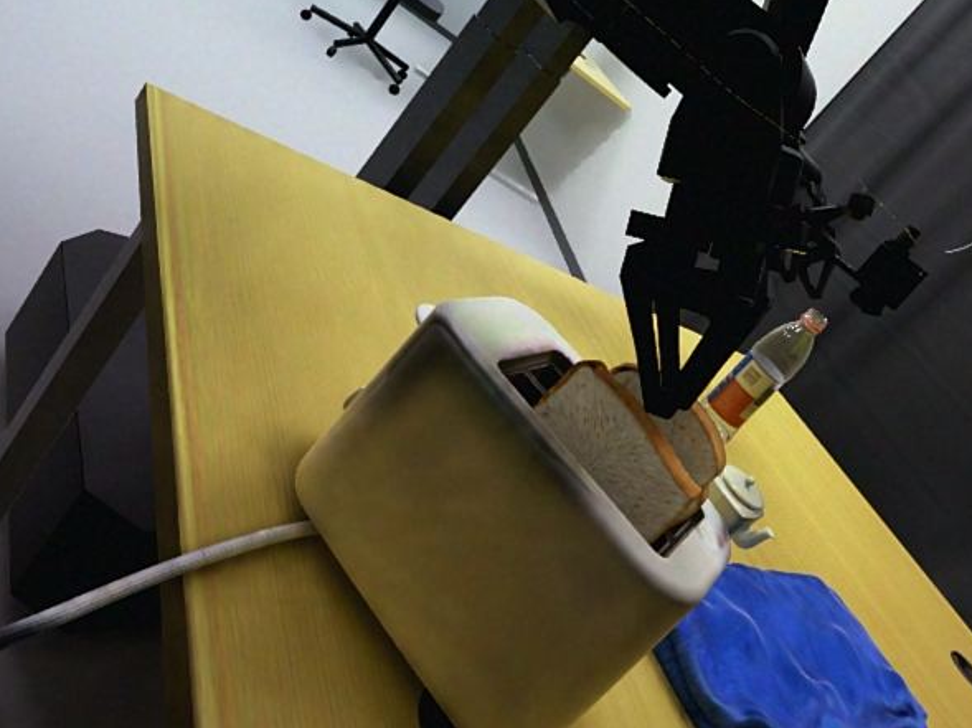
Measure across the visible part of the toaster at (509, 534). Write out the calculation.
True span ≈ 21.1 cm
Endpoints: (371, 380), (630, 669)
Span in pixels = √((630 − 371)² + (669 − 380)²) = 388 px
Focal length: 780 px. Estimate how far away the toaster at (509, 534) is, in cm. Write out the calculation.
Depth = focal length × true span / span in pixels = 780 × 21.1 / 388 = 42.4 cm
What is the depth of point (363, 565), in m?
0.452
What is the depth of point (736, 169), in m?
0.380
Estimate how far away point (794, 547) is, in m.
0.962
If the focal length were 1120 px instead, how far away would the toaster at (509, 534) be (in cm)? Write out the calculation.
Depth = focal length × true span / span in pixels = 1120 × 21.1 / 388 = 60.9 cm
